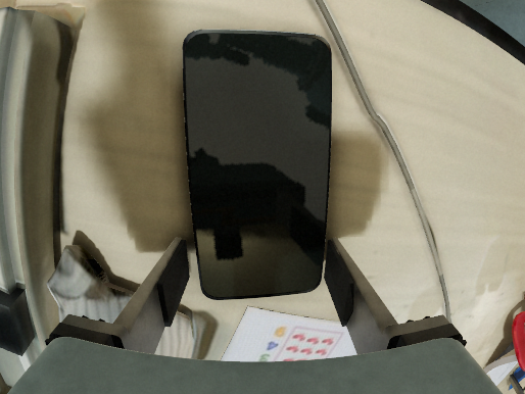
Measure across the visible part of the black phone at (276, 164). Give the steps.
Physical span ≈ 8.4 cm
Opposite edges: (187, 164), (329, 164)
Span in pixels = 329 − 187 = 142 px
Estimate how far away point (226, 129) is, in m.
0.163
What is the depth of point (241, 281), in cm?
18.2
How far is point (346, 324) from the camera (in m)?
0.130
